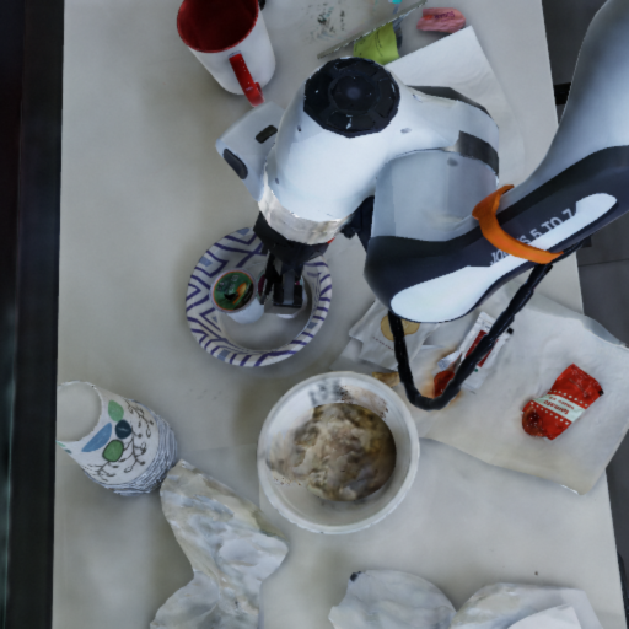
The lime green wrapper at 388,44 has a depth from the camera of 1.36 m.
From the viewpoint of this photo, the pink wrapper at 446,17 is 1.37 m away.
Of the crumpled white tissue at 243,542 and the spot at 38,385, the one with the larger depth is the crumpled white tissue at 243,542.
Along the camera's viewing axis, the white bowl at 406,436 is 1.19 m out.
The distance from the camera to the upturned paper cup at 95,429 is 1.14 m.
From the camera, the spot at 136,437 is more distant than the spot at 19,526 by 0.60 m.
